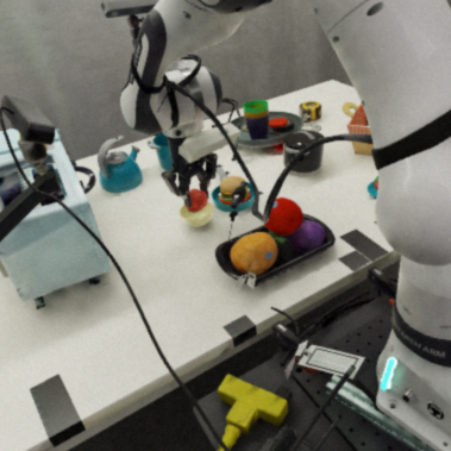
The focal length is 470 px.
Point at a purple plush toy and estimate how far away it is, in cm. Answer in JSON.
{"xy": [296, 240], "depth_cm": 98.4}
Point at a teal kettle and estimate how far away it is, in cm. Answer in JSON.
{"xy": [112, 179], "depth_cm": 126.6}
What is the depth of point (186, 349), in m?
0.832
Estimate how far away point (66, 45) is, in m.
1.698
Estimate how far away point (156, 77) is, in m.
0.729
